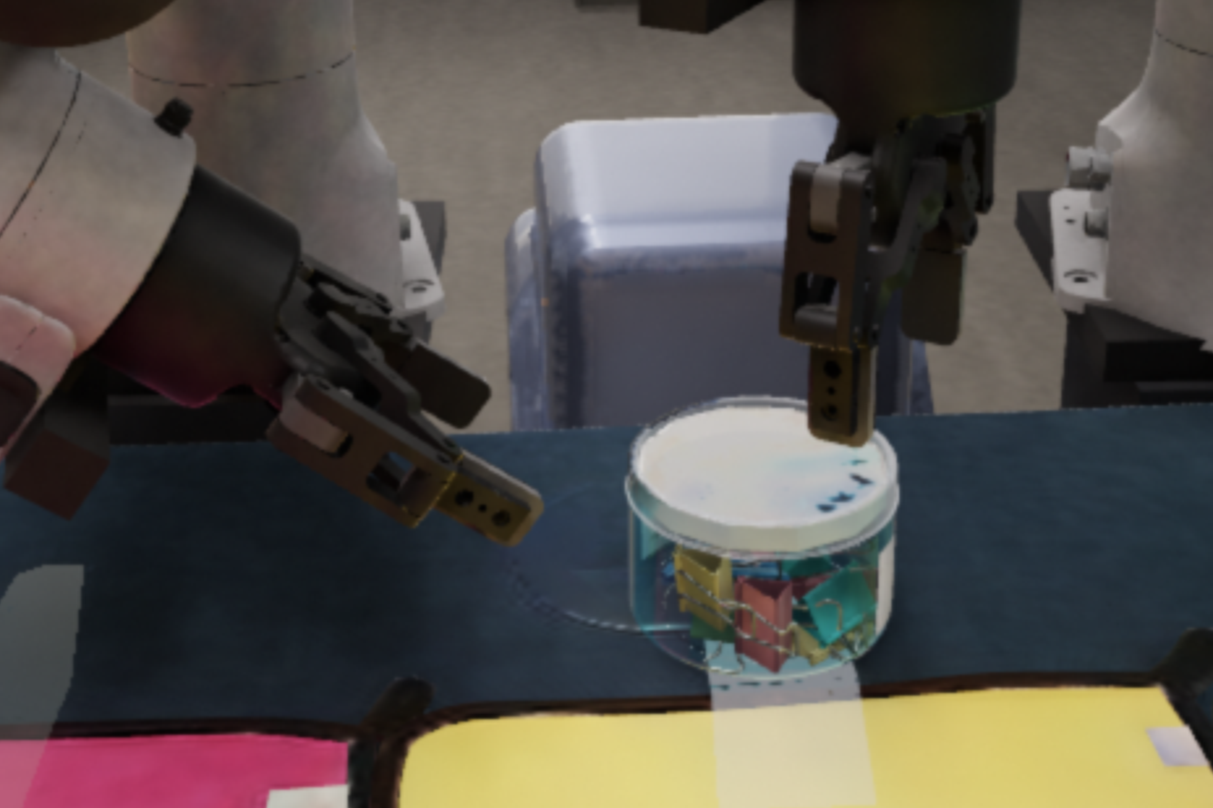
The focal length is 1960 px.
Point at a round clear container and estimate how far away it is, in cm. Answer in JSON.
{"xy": [683, 607], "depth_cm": 72.2}
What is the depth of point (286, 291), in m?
0.657
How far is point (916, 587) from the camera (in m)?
0.780
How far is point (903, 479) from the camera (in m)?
0.860
